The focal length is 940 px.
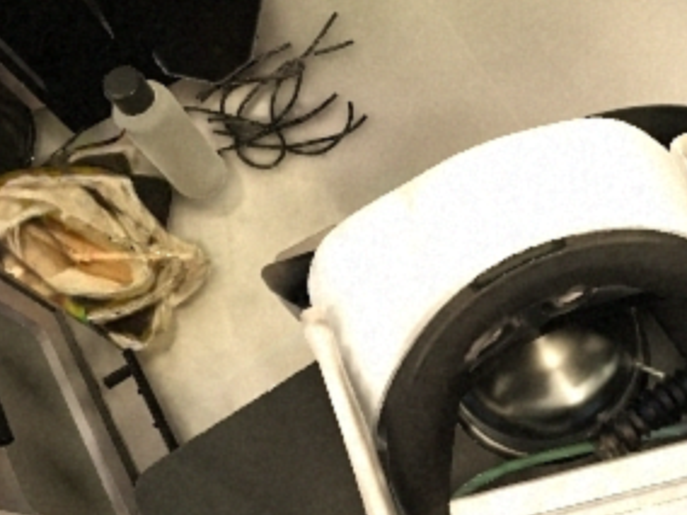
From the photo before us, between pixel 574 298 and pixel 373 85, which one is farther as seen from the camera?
pixel 373 85

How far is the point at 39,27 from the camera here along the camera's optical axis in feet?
4.50

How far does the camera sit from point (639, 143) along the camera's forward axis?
0.37 m

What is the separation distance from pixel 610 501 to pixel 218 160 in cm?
106.6

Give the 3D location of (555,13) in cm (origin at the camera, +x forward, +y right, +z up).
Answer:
(140.6, 32.2, 37.4)

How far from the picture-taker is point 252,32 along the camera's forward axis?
141.8 cm

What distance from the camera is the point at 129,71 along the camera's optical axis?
1.22 meters

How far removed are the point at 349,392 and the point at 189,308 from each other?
1018 millimetres

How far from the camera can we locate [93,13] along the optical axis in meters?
1.39

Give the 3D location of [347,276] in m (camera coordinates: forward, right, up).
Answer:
(0.378, 0.002, -0.008)

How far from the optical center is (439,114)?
1387mm

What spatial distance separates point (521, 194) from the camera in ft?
1.18

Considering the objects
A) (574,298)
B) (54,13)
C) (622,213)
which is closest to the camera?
(622,213)

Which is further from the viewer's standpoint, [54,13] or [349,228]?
[54,13]

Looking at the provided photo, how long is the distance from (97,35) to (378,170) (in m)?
0.44

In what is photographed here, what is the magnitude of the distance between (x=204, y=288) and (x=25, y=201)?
0.25 m

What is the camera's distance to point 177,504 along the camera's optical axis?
20.15 inches

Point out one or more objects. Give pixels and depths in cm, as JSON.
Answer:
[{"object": "flask", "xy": [187, 160], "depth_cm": 133.8}, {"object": "floor cables", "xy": [204, 95], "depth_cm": 147.9}, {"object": "oven drawer", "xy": [139, 421], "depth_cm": 119.6}]
